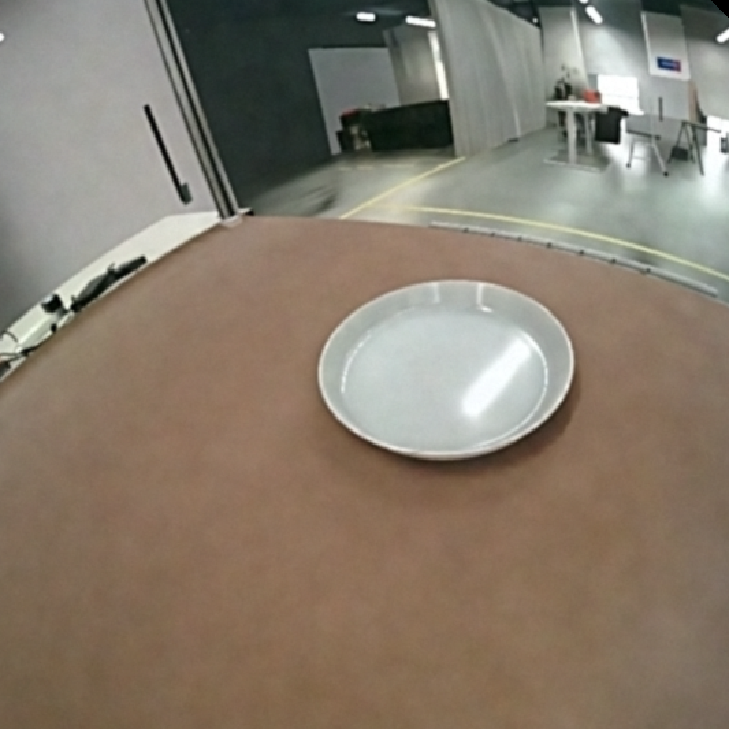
[request] What is the Euclidean distance between pixel [22, 408] and the plate seen at [432, 350]? Measure in cm. A rough figure will do. Leave out the unit.
[reply] 62
[request] How far is the plate seen at [432, 350] from where the picture was taken? Measure in cm. A rough figure will do. Leave out the unit.
[reply] 28
[request] camera to pixel [688, 354] distance pls
Measure in cm. A rough figure will do. Leave out the unit.
[reply] 22
[request] Estimate the distance from the camera to pixel [540, 614]. Measure in cm. A rough figure will do. Leave out the unit.
[reply] 13
[request] Of pixel [41, 571] and pixel [22, 408], which is a longer way from the camera?
[reply] pixel [22, 408]
[request] does the camera sit more than 9 cm from pixel [289, 680]
[reply] Yes
[request] Compare the depth of pixel [92, 389] and pixel [174, 54]; which is closer to the camera?
[reply] pixel [92, 389]
[request] Tell me how far it is between pixel [688, 354] and pixel [92, 389]. Measure in cm. A rough figure will do. Leave out the unit.
[reply] 64
